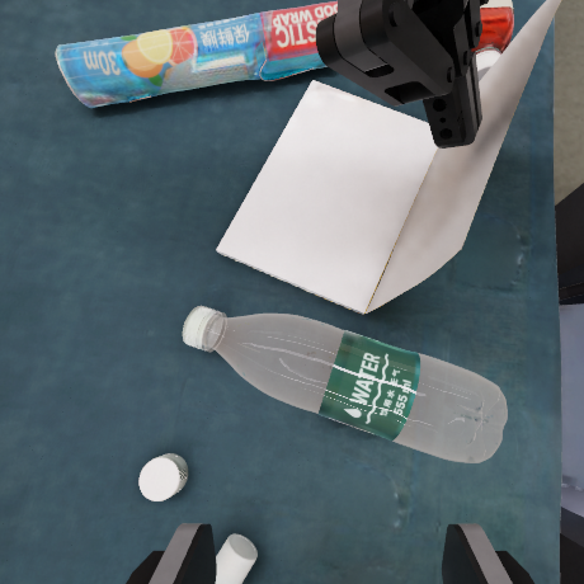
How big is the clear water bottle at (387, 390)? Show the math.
Physical size ≈ 21.0 cm
Endpoints: (204, 330), (502, 429)
Size in pixels = √((502 - 204)² + (429 - 330)²) = 314 px
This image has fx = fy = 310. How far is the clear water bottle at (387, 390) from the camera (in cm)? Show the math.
Depth = focal length × physical size / size in pixels = 310 × 21.0 / 314 = 20.7 cm
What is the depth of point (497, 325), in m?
0.271
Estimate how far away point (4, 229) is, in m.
0.289
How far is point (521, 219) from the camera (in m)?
0.293
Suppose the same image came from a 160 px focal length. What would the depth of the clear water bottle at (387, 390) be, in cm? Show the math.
Depth = focal length × physical size / size in pixels = 160 × 21.0 / 314 = 10.7 cm
